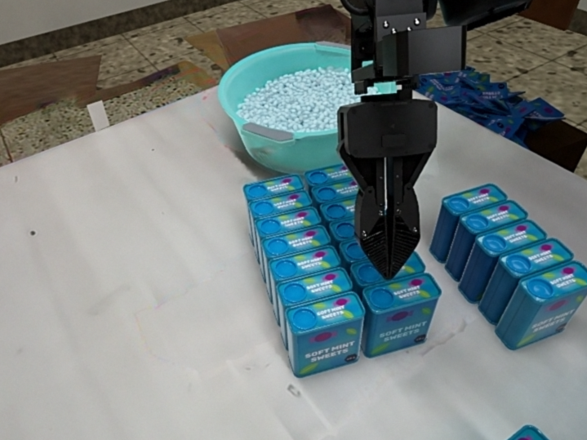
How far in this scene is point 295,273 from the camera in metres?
0.549

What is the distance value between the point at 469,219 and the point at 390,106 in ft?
0.869

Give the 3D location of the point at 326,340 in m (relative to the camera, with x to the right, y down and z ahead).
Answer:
(0.036, 0.132, 0.517)

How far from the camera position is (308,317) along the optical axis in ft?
1.676

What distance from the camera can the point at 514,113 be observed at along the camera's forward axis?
117.8 centimetres

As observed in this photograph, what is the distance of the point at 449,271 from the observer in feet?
2.175

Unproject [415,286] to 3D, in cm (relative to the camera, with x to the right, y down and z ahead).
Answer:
(13.8, 7.5, 53.2)

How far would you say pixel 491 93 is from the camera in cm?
124.6

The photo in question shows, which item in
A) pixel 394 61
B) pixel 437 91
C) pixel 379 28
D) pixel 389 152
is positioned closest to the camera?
pixel 394 61

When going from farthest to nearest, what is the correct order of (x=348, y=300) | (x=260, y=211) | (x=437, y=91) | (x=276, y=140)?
(x=437, y=91)
(x=276, y=140)
(x=260, y=211)
(x=348, y=300)

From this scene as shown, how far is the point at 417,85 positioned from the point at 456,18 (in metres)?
0.069

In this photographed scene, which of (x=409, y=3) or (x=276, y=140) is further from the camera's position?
(x=276, y=140)

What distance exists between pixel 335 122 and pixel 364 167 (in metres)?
0.399

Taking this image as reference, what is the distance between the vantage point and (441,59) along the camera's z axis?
30.4 centimetres

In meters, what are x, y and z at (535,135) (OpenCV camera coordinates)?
(0.608, -0.211, 1.202)

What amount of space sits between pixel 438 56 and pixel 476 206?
1.184ft

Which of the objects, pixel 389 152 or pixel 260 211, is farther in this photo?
pixel 260 211

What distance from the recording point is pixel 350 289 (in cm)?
52.9

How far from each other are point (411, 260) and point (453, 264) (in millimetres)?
119

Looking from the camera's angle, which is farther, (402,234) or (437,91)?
(437,91)

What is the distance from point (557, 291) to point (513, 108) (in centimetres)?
80.7

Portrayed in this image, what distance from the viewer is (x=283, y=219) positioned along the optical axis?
0.615 metres

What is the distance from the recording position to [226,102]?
819 mm
